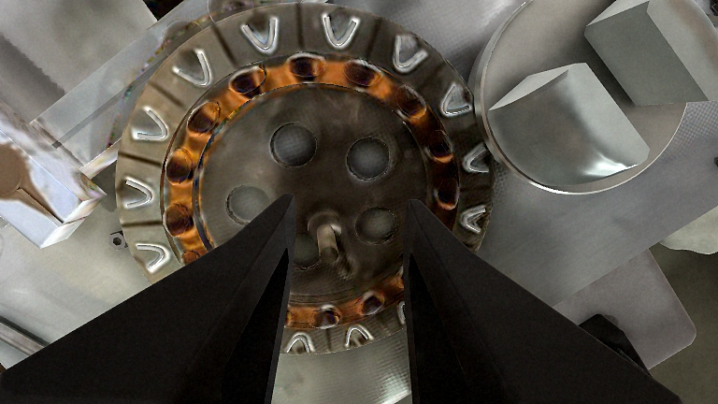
Checking: how far is the spot at (326, 279) from my camera right now?
224 millimetres

How far apart, point to point, are the spot at (168, 171) and the spot at (359, 223)?
91 millimetres

nearer the camera? the spot at (168, 171) or the spot at (359, 223)
The spot at (168, 171)

Not the pixel distance, the real one: how far is the spot at (166, 165) from the spot at (326, 279)?
93 millimetres

Find the distance between the spot at (166, 165) and the camera.
179 millimetres

